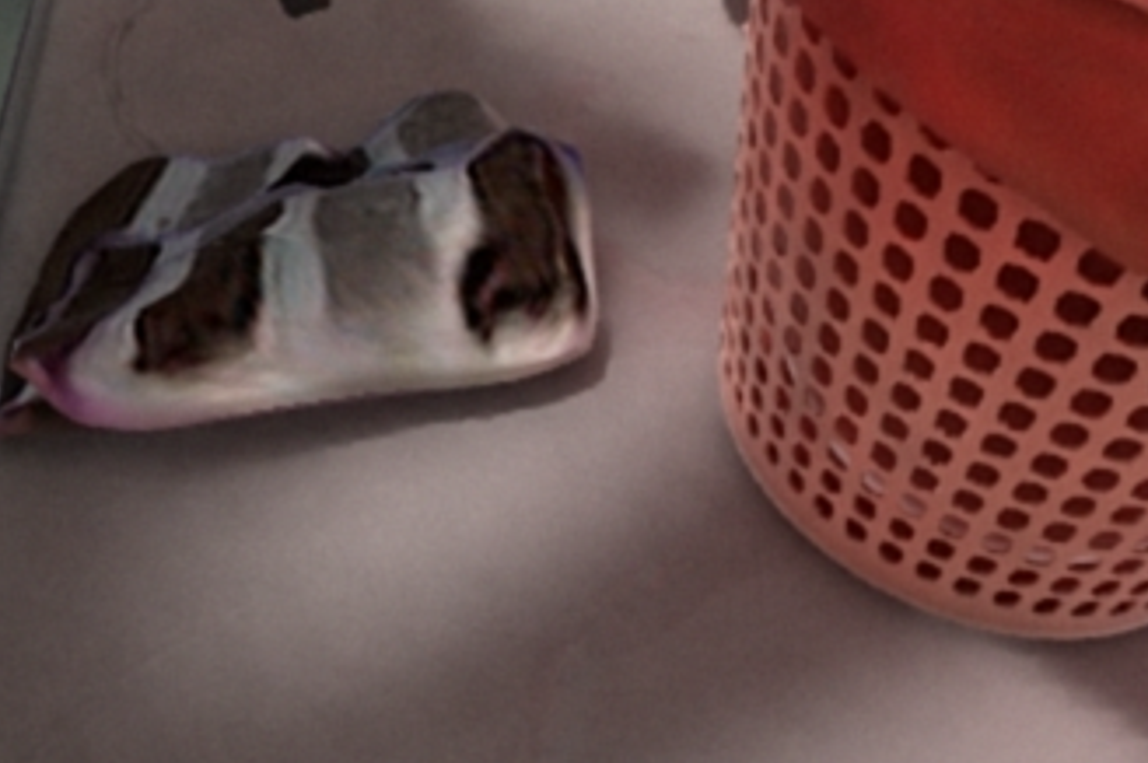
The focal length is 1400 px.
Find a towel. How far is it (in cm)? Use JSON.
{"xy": [453, 281], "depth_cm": 48.8}
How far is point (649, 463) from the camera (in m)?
0.490
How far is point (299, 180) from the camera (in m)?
0.530
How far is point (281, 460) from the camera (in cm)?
47.3
